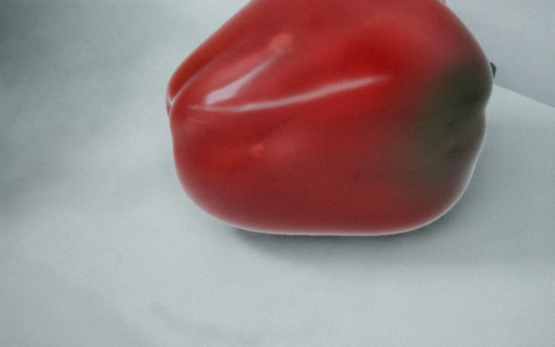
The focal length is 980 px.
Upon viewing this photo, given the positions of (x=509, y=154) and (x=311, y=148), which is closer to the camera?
(x=311, y=148)

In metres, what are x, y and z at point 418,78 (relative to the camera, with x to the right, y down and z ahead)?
(0.036, -0.024, 0.252)

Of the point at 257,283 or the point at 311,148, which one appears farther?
the point at 257,283

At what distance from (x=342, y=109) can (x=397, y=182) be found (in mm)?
28

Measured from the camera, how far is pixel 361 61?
0.253 metres

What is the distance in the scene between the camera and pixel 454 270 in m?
0.290

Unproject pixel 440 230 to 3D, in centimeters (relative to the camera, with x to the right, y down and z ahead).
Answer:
(5.0, 1.8, 30.1)

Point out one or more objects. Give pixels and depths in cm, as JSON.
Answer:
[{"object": "red bell pepper", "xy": [412, 139], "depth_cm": 25.7}]

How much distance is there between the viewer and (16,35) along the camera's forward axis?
1.238 ft

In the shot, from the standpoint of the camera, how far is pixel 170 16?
0.386m

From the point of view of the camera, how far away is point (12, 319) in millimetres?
278

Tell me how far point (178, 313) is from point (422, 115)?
0.293 ft

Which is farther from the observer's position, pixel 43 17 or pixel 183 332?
pixel 43 17

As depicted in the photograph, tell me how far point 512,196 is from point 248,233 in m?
0.085

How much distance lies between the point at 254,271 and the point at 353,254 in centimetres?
3.1

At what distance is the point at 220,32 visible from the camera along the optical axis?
0.276 metres

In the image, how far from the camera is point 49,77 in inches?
14.10

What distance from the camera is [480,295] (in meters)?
0.283
